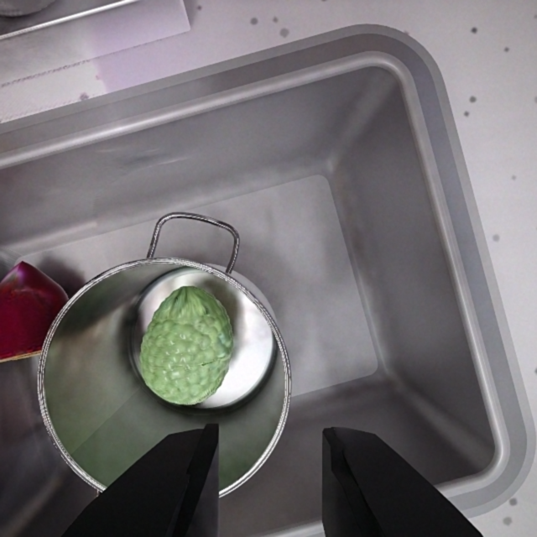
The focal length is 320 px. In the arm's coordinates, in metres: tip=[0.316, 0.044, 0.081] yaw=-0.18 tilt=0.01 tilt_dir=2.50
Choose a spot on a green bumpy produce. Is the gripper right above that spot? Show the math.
Green bumpy produce: at (182, 336)
Where the gripper would land: (271, 352)
Error right in the image ≈ -0.038 m
Error up in the image ≈ 0.020 m
Image right, in the arm's axes = (cos(yaw), sin(yaw)) = (cos(-0.18), sin(-0.18)) = (0.984, -0.179)
Image up, in the arm's axes = (-sin(yaw), cos(yaw)) = (0.179, 0.984)
Move = error right × image right + error up × image up = -0.038 × (0.984, -0.179) + 0.020 × (0.179, 0.984) = (-0.034, 0.026) m
Goal = tip + move = (0.316, 0.044) + (-0.034, 0.026) = (0.282, 0.070) m
Distance to move = √((-0.034)² + 0.026²) = 0.043 m
Lined up (within 0.02 m)? 0.043 ≥ 0.02, so no
